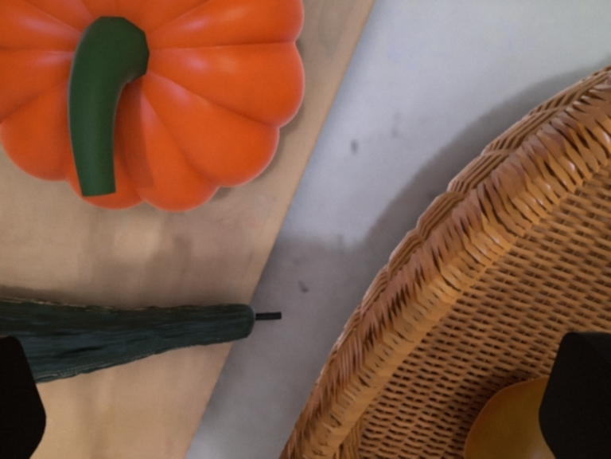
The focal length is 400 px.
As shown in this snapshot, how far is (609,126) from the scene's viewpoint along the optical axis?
0.09m

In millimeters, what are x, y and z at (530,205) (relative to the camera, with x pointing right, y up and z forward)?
(55, 6, 96)

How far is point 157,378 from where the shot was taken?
0.18 meters

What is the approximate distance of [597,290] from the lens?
0.720 ft

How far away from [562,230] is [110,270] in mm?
216

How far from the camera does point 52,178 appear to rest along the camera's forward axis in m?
0.10

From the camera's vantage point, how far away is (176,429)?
0.642 ft

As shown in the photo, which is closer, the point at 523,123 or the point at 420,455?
the point at 523,123

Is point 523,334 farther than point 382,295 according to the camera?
Yes

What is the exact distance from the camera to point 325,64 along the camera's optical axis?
0.14 metres

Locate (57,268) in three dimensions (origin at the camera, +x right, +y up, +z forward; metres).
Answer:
(-0.099, -0.016, 0.158)

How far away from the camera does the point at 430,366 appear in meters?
0.22

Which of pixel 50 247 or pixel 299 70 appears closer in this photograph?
pixel 299 70

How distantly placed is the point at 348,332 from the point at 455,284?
0.06 metres

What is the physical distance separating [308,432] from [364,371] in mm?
35

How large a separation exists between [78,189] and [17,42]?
0.116 ft

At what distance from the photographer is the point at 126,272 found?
163 millimetres
